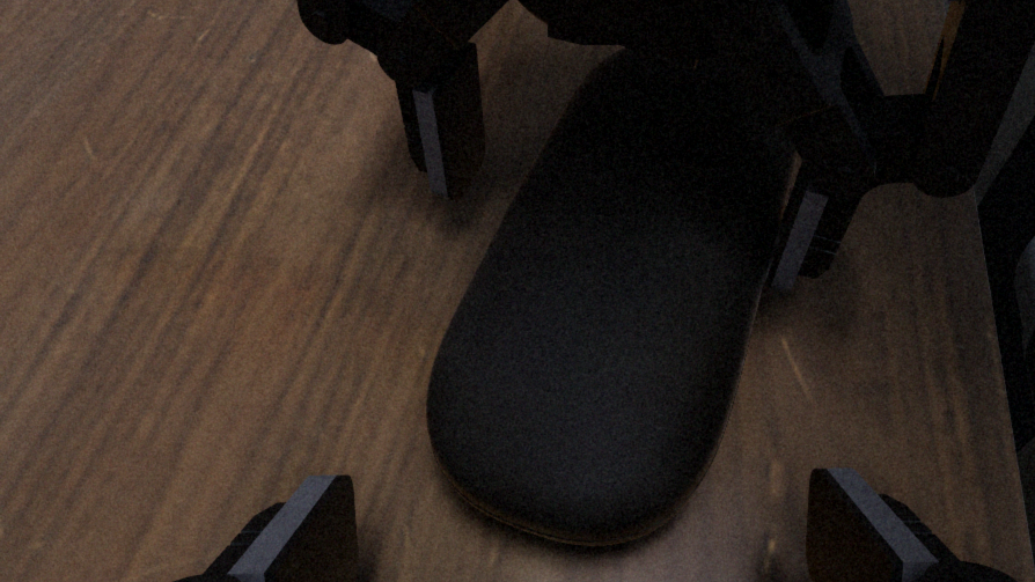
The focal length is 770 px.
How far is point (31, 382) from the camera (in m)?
0.20
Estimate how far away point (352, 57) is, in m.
0.28
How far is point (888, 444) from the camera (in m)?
0.20
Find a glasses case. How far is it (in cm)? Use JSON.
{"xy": [645, 205], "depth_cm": 19.2}
